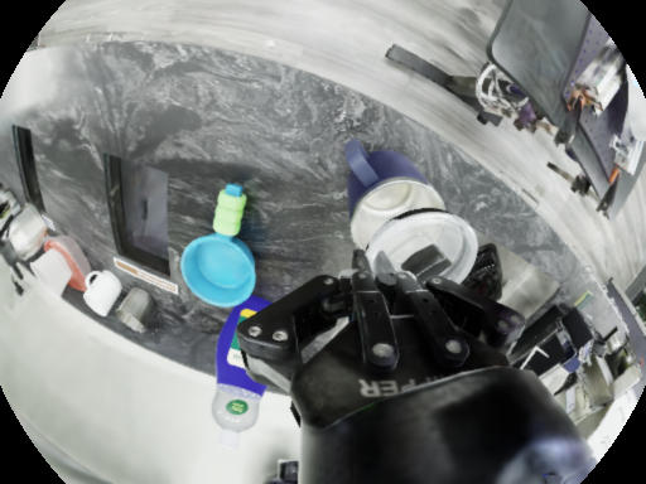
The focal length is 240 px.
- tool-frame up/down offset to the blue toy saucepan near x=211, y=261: Down by 8.2 centimetres
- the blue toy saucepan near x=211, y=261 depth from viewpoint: 36.1 centimetres
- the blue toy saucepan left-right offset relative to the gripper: Left by 21.0 centimetres
